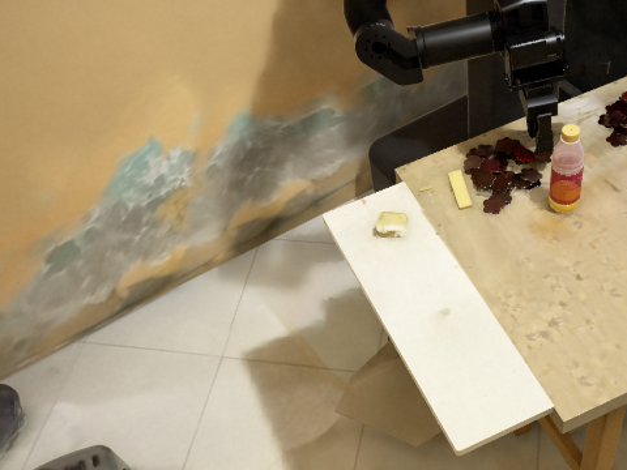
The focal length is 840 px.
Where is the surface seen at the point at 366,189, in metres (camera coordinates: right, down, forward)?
(0.155, -0.132, 2.461)

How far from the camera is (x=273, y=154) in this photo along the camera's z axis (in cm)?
221.2

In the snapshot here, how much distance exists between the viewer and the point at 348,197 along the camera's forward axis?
2.44 meters

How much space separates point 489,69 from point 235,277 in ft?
3.06

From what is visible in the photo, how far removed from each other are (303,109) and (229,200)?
31.3cm

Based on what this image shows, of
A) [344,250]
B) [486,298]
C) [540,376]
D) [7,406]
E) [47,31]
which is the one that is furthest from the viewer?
[7,406]

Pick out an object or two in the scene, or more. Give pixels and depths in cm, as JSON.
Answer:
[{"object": "long yellow block", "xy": [465, 203], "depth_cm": 156.6}, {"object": "plastic bottle", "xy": [562, 163], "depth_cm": 143.2}]

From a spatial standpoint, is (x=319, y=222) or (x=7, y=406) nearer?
(x=7, y=406)

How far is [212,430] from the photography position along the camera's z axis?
202.4 centimetres

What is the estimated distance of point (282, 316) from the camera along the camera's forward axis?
2215 millimetres

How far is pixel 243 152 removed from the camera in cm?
216.0

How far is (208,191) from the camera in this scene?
7.165ft

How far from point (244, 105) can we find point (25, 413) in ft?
3.12

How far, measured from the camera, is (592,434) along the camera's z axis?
1443 millimetres

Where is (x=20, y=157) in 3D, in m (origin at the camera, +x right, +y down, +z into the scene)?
(-0.647, -0.172, 1.874)

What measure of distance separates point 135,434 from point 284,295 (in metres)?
0.52

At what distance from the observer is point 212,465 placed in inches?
77.27

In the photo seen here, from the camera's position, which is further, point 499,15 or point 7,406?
point 7,406
